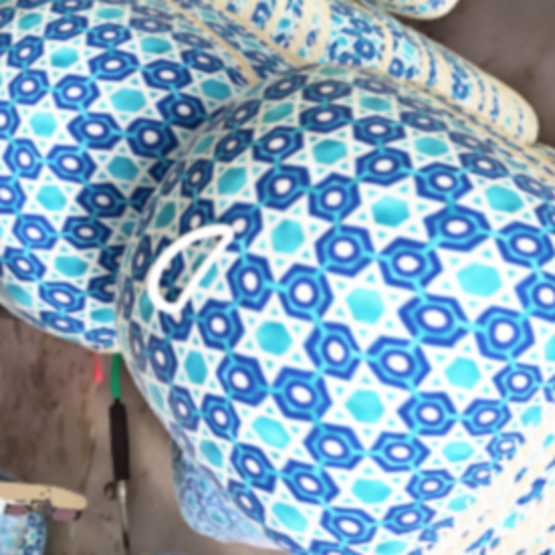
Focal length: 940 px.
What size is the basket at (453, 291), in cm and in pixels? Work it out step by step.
Physical size ≈ 20.3 cm
Edges: (171, 167), (531, 455)
Apparent size = sqrt((531 - 171)^2 + (455 - 167)^2) = 461 px
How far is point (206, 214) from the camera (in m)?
0.410
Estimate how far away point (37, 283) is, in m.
0.550
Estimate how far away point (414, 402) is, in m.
0.373
